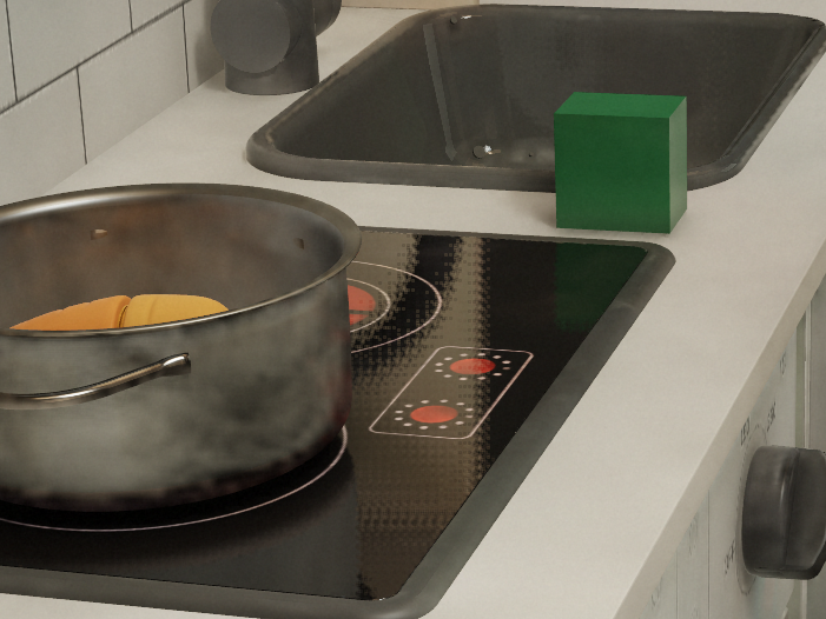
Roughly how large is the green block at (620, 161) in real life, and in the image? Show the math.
Physical span ≈ 4.5 cm
Edges: (620, 94), (620, 231)
Span in the image = 231 - 94 = 137 px
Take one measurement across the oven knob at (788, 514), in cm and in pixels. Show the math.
Physical span ≈ 4.0 cm
Edges: (782, 578), (796, 447)
Span in the image = √((796 - 782)² + (578 - 447)²) = 132 px
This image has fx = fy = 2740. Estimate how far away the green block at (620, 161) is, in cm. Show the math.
Depth = focal length × physical span / span in the image = 2740 × 4.5 / 137 = 90.0 cm
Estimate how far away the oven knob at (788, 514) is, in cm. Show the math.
Depth = focal length × physical span / span in the image = 2740 × 4.0 / 132 = 83.0 cm
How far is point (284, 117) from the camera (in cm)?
100.5
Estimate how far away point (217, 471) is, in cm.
67.1
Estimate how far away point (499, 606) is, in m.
0.633
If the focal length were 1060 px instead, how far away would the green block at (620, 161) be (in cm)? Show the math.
Depth = focal length × physical span / span in the image = 1060 × 4.5 / 137 = 34.8 cm
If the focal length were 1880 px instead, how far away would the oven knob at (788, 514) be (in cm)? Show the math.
Depth = focal length × physical span / span in the image = 1880 × 4.0 / 132 = 57.0 cm
